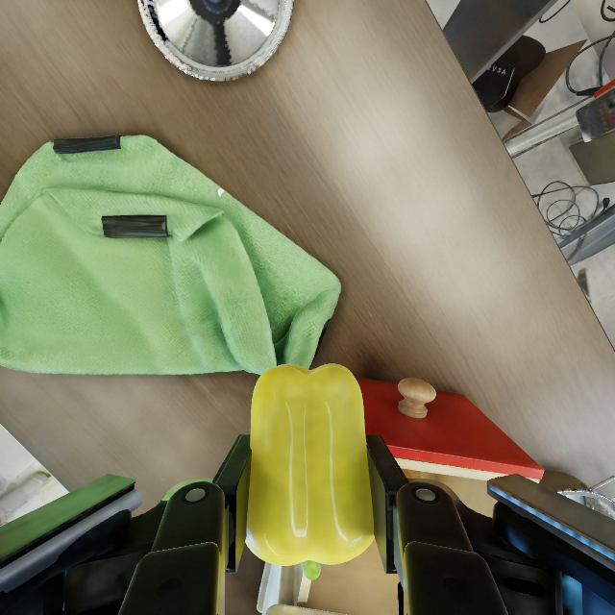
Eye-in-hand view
The gripper should point straight at the green cloth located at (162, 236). How far must it move in each in-plane direction, in millimetres?

101 millimeters left, 106 millimeters up

In the approach direction, what's the distance between the fingertips and the green cloth, in millimetres?

102 millimeters

